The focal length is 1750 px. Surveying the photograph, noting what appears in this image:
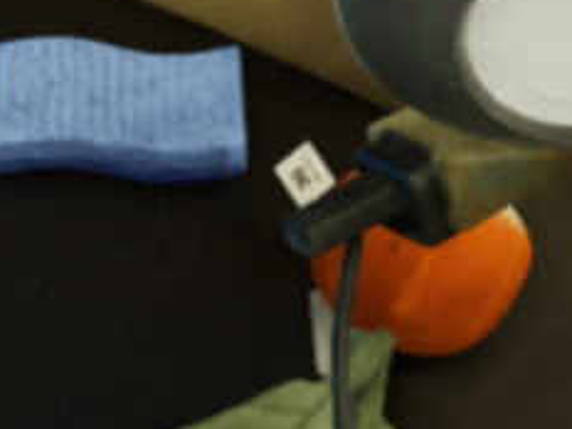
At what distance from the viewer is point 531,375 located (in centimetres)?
67.9

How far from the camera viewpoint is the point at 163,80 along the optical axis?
2.506 ft

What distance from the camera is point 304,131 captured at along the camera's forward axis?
0.773m

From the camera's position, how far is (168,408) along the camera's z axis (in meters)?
0.665

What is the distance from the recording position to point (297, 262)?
718 millimetres

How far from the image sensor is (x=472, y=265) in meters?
0.643

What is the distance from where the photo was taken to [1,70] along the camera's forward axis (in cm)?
76.4

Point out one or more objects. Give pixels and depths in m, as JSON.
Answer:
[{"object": "blue sponge", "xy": [200, 94], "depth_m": 0.757}]
